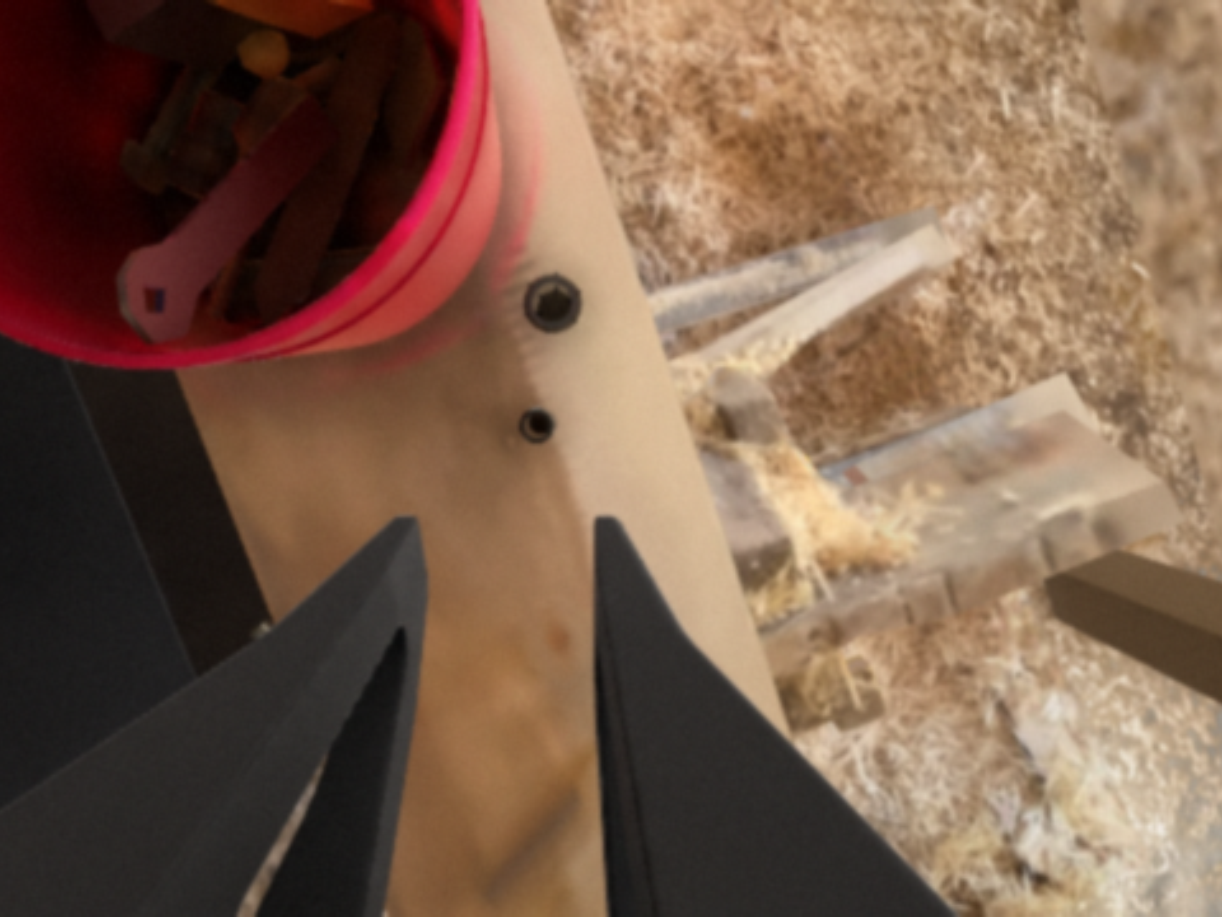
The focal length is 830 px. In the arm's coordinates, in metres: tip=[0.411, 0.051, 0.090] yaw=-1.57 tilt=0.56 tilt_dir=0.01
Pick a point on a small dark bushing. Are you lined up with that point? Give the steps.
Small dark bushing: pixel (574, 314)
Going straight down, the gripper lands at: (552, 462)
Gap right in the image ≈ 0.006 m
Gap up in the image ≈ 0.041 m
Image right, in the arm's axes = (cos(yaw), sin(yaw)) = (cos(-1.57), sin(-1.57)) = (0.001, -1.000)
Image up, in the arm's axes = (-sin(yaw), cos(yaw)) = (1.000, 0.001)
Move = gap right × image right + gap up × image up = 0.006 × (0.001, -1.000) + 0.041 × (1.000, 0.001) = (0.041, -0.006) m
New position = tip + move = (0.411, 0.051) + (0.041, -0.006) = (0.452, 0.045) m
Distance to move = √(0.041² + (-0.006)²) = 0.041 m
Lined up (within 0.02 m)? 0.041 ≥ 0.02, so no
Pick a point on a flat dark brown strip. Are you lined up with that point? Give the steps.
Flat dark brown strip: pixel (367, 80)
Going straight down, the gripper lands at: (552, 462)
Gap right in the image ≈ -0.047 m
Gap up in the image ≈ 0.102 m
Image right, in the arm's axes = (cos(yaw), sin(yaw)) = (cos(-1.57), sin(-1.57)) = (0.001, -1.000)
Image up, in the arm's axes = (-sin(yaw), cos(yaw)) = (1.000, 0.001)
Move = gap right × image right + gap up × image up = -0.047 × (0.001, -1.000) + 0.102 × (1.000, 0.001) = (0.102, 0.047) m
New position = tip + move = (0.411, 0.051) + (0.102, 0.047) = (0.513, 0.098) m
Distance to move = √(0.102² + 0.047²) = 0.112 m
Lined up (within 0.02 m)? 0.112 ≥ 0.02, so no
